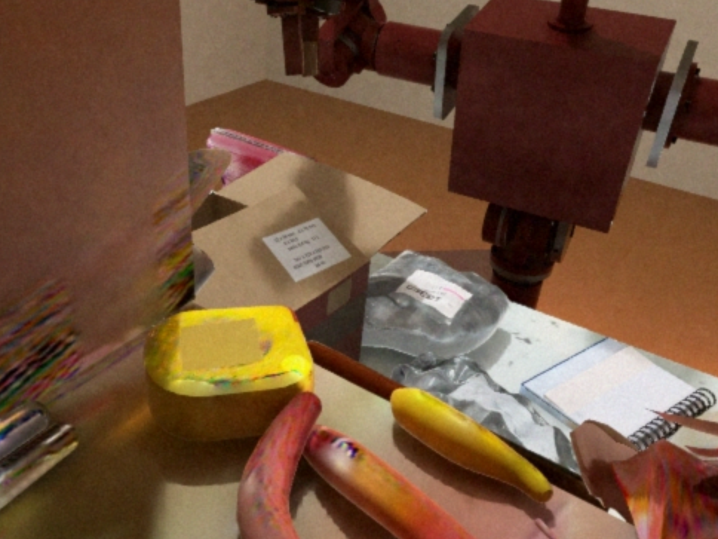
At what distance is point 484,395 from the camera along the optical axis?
783 mm

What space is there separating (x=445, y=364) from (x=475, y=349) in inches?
6.95

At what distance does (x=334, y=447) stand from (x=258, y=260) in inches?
20.52

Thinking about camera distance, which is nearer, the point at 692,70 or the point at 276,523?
the point at 276,523

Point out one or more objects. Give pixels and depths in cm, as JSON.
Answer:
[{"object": "yellow block", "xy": [232, 352], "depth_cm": 32.1}, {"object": "yellow tapered rod", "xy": [453, 429], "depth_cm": 30.7}, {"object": "red-orange cylinder", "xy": [427, 529], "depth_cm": 24.9}]

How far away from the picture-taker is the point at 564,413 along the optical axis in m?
0.893

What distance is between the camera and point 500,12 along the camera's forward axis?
113.0 cm

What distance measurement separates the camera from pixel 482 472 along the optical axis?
0.305 meters

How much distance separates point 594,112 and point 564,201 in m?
0.168

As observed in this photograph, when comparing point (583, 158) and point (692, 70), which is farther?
point (583, 158)

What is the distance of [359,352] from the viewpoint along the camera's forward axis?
959 mm

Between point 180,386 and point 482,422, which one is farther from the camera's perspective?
point 482,422

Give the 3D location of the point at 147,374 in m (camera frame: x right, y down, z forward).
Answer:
(-0.094, 0.047, 0.307)

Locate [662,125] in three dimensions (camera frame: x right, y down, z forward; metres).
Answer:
(0.439, -0.208, 1.042)

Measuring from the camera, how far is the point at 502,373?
97.8 centimetres

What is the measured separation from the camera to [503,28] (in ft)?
3.554

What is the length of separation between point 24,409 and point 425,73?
1011mm

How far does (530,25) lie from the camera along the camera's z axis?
109.0 cm
